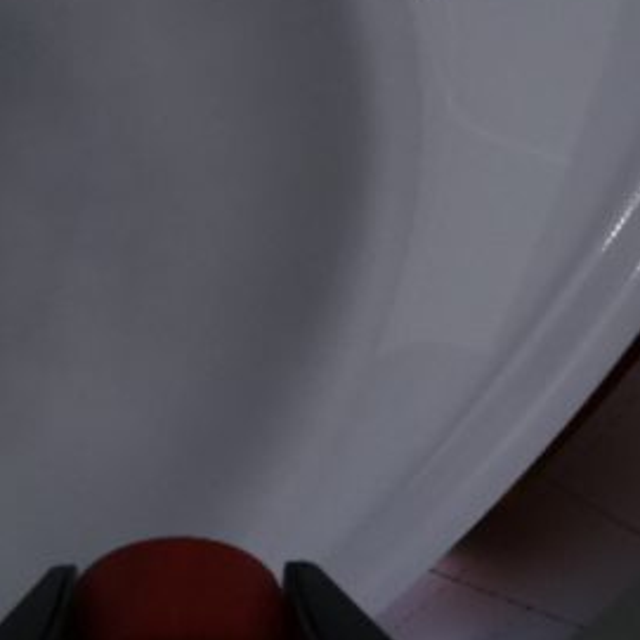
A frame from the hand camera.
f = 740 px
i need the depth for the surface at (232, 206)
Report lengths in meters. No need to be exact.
That's 0.25m.

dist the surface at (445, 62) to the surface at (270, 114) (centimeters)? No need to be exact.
Around 6cm.

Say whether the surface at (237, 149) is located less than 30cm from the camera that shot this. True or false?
True

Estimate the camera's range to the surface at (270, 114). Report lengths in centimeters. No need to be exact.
The surface at (270, 114) sits about 22cm away.

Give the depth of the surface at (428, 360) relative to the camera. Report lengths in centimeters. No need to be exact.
It's about 23cm away.

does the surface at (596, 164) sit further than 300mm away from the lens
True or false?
False

